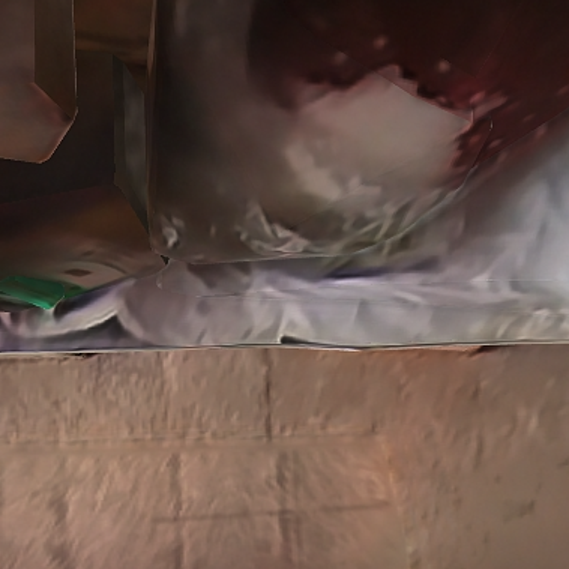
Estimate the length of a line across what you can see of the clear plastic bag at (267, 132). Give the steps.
True span ~ 21.6 cm
Opposite edges: (145, 132), (489, 132)
Span in pixels = 489 - 145 = 344 px
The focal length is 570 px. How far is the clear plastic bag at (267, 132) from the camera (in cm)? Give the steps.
Depth = focal length * true span / span in pixels = 570 * 21.6 / 344 = 35.8 cm
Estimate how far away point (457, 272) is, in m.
0.440
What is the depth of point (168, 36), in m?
0.309
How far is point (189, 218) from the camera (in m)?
0.393
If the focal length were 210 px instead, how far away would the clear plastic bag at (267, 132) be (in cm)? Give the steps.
Depth = focal length * true span / span in pixels = 210 * 21.6 / 344 = 13.2 cm
